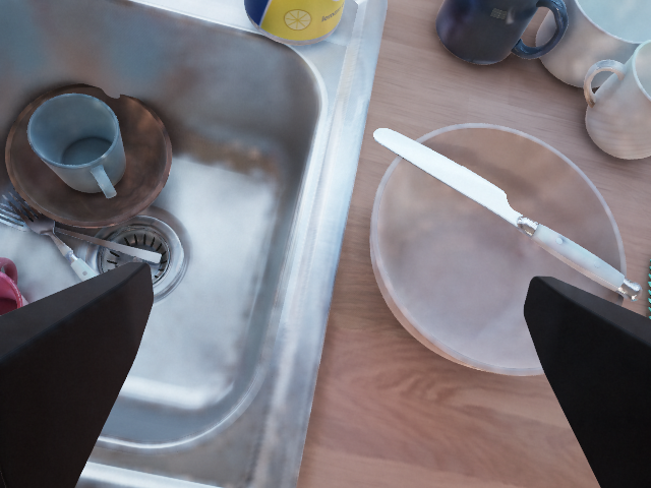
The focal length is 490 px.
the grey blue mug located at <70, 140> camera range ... 60.0 cm
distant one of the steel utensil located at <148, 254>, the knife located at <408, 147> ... The steel utensil
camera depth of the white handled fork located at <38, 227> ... 57.3 cm
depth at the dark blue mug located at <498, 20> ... 46.6 cm
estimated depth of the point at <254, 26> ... 48.8 cm
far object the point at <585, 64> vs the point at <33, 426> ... The point at <585, 64>
